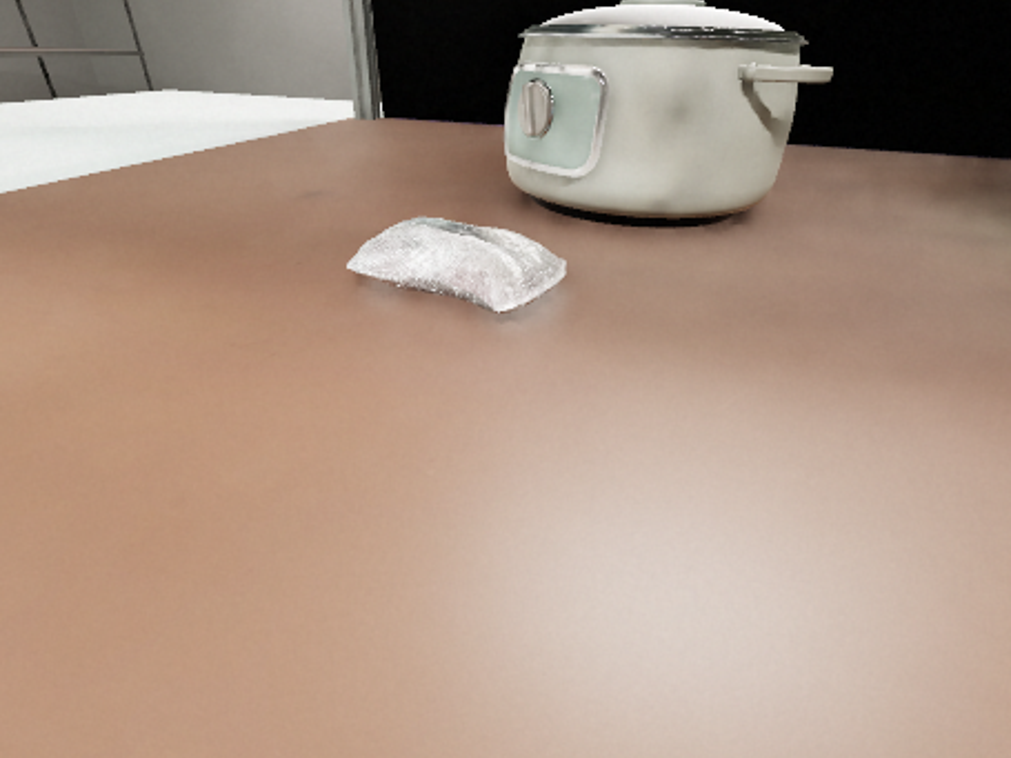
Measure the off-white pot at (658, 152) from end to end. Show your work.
Physical size ≈ 23.3 cm
Opposite edges: (504, 127), (788, 135)
Size in pixels = √((788 − 504)² + (135 − 127)²) = 284 px
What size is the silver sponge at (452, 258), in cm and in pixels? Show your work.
Physical size ≈ 11.5 cm
Opposite edges: (371, 238), (555, 285)
Size in pixels = √((555 − 371)² + (285 − 238)²) = 190 px
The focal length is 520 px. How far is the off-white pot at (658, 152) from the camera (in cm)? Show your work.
Depth = focal length × physical size / size in pixels = 520 × 23.3 / 284 = 42.7 cm
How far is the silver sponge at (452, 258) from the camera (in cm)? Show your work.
Depth = focal length × physical size / size in pixels = 520 × 11.5 / 190 = 31.5 cm
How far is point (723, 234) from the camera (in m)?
0.443
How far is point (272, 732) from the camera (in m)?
0.116
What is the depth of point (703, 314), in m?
0.307
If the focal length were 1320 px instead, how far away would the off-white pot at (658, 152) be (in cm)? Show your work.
Depth = focal length × physical size / size in pixels = 1320 × 23.3 / 284 = 108.3 cm
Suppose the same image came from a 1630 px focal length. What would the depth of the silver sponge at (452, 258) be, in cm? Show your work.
Depth = focal length × physical size / size in pixels = 1630 × 11.5 / 190 = 98.7 cm
